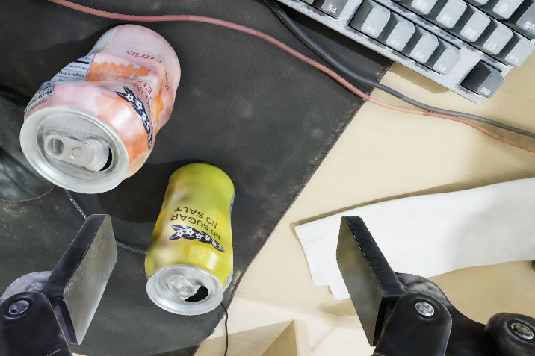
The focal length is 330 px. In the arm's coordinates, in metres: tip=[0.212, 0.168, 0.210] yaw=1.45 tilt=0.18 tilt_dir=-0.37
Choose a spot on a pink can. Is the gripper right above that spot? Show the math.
Pink can: pixel (93, 110)
Spot straight below the gripper: (237, 75)
Error right in the picture: about -0.066 m
Error up in the picture: about 0.026 m (as if seen from straight overhead; perspective puts the point's pixel below the landing spot)
Picture right, in the arm's axes = (cos(yaw), sin(yaw)) = (cos(1.45), sin(1.45)) = (0.121, 0.993)
Picture up, in the arm's axes = (-sin(yaw), cos(yaw)) = (-0.993, 0.121)
Move = error right * picture right + error up * picture up = -0.066 * (0.121, 0.993) + 0.026 * (-0.993, 0.121) = (-0.034, -0.062) m
New position = tip + move = (0.212, 0.168) + (-0.034, -0.062) = (0.178, 0.106) m
Length of the move = sqrt((-0.034)^2 + (-0.062)^2) = 0.071 m
Lined up (within 0.02 m)? 0.071 >= 0.02, so no
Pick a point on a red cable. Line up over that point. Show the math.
Red cable: pixel (349, 86)
Spot straight below the gripper: (237, 75)
Error right in the picture: about 0.087 m
Error up in the picture: about -0.004 m
Picture right, in the arm's axes = (cos(yaw), sin(yaw)) = (cos(1.45), sin(1.45)) = (0.121, 0.993)
Picture up, in the arm's axes = (-sin(yaw), cos(yaw)) = (-0.993, 0.121)
Move = error right * picture right + error up * picture up = 0.087 * (0.121, 0.993) + (-0.004) * (-0.993, 0.121) = (0.014, 0.086) m
New position = tip + move = (0.212, 0.168) + (0.014, 0.086) = (0.226, 0.254) m
Length of the move = sqrt(0.014^2 + 0.086^2) = 0.087 m
Lined up before the move (within 0.02 m)? 0.087 >= 0.02, so no
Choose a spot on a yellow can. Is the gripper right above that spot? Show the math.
Yellow can: pixel (190, 255)
Spot straight below the gripper: (237, 75)
Error right in the picture: about -0.028 m
Error up in the picture: about -0.086 m
Picture right, in the arm's axes = (cos(yaw), sin(yaw)) = (cos(1.45), sin(1.45)) = (0.121, 0.993)
Picture up, in the arm's axes = (-sin(yaw), cos(yaw)) = (-0.993, 0.121)
Move = error right * picture right + error up * picture up = -0.028 * (0.121, 0.993) + (-0.086) * (-0.993, 0.121) = (0.082, -0.038) m
New position = tip + move = (0.212, 0.168) + (0.082, -0.038) = (0.294, 0.130) m
Length of the move = sqrt(0.082^2 + (-0.038)^2) = 0.090 m
Lined up (within 0.02 m)? 0.090 >= 0.02, so no
